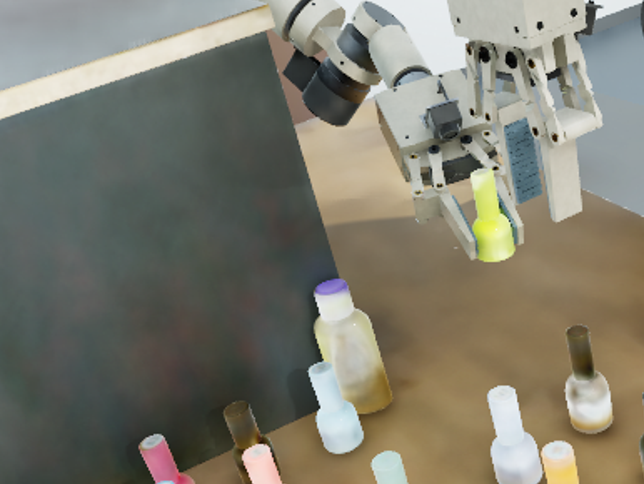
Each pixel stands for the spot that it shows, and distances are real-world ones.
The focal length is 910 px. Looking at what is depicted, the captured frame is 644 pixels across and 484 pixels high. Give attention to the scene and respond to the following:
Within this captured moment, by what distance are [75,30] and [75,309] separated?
0.23 m

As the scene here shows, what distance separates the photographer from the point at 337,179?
117.2 centimetres

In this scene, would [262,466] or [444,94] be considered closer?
[262,466]

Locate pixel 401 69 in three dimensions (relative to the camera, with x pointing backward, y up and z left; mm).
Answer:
(-834, 156, -72)

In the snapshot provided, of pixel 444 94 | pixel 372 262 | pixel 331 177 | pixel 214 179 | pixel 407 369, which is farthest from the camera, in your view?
pixel 331 177

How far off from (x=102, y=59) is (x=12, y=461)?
28.4 cm

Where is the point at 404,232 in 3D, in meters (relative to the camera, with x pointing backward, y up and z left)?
(-0.970, 0.010, -0.088)

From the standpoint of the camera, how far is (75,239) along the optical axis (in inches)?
23.98

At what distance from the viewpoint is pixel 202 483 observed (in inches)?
26.46

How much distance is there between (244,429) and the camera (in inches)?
24.75

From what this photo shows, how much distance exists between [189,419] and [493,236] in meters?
0.27

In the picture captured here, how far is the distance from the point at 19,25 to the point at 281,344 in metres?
0.39

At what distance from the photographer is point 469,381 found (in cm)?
69.2

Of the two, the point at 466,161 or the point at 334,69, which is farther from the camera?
the point at 334,69

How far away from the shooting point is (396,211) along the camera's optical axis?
1.03 meters

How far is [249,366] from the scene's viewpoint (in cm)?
68.1

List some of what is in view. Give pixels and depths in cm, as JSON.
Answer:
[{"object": "lime bottle", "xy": [498, 246], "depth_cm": 68.9}]

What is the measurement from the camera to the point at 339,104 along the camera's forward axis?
37.10 inches
